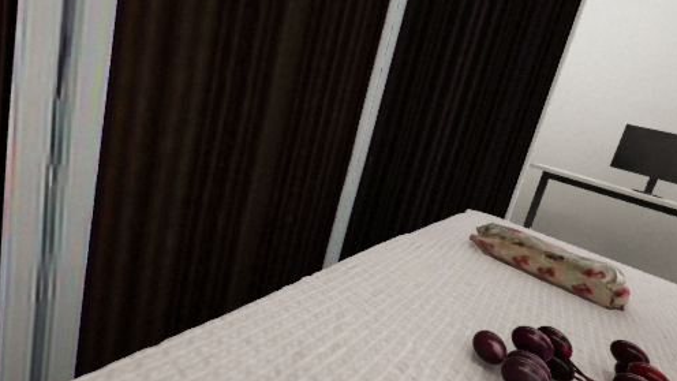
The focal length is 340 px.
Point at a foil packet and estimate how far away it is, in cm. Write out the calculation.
Position in the image: (527, 250)
Endpoints: (544, 281), (559, 245)
Span in pixels = √((559 − 544)² + (281 − 245)²) = 39 px
Actual span ≈ 4.6 cm
Distance = focal length × actual span / span in pixels = 340 × 4.6 / 39 = 40.1 cm
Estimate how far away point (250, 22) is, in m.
0.381
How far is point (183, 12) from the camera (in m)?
0.313
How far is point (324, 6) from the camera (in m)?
0.485
